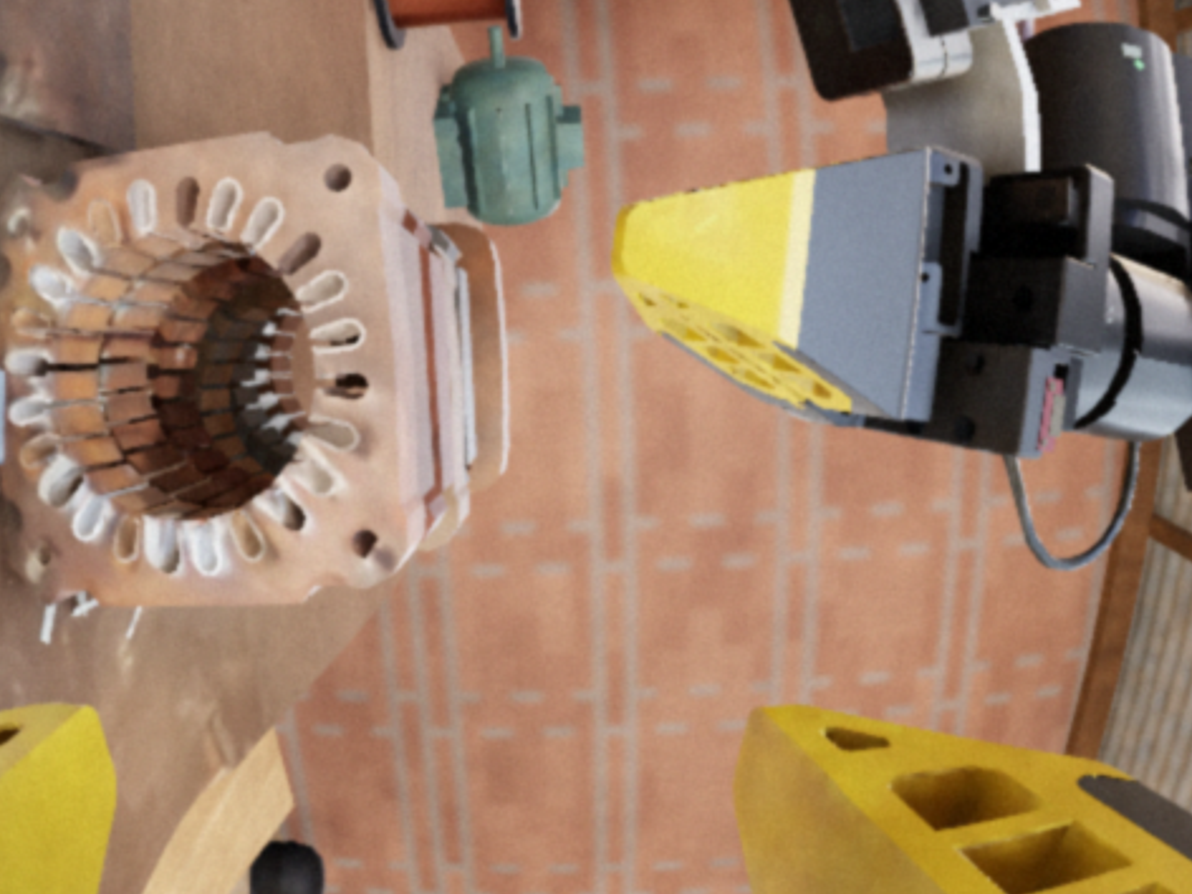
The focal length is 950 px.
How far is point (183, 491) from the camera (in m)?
0.273
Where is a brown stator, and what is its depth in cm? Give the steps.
Location: (92, 524)
Opposite edges: (185, 144), (222, 605)
Size in the image = √((222 − 185)² + (605 − 144)²) = 462 px
Actual size ≈ 11.6 cm
Distance = focal length × actual size / size in the image = 950 × 11.6 / 462 = 23.9 cm
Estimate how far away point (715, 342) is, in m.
0.206
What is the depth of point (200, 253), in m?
0.263
